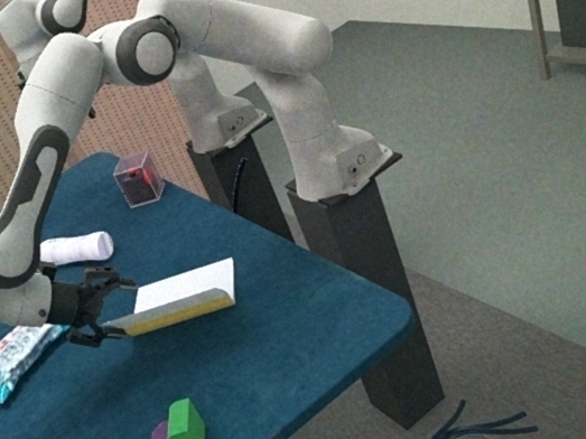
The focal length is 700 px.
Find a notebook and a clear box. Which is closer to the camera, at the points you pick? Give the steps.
Notebook: at (161, 306), depth ≈ 120.8 cm
Clear box: at (133, 173), depth ≈ 175.3 cm
Depths: 120.8 < 175.3
Closer to the camera: notebook
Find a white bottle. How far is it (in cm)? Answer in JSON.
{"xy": [101, 243], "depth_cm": 162.3}
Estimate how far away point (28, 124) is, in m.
1.09
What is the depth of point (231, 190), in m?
1.94
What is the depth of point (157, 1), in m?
1.19
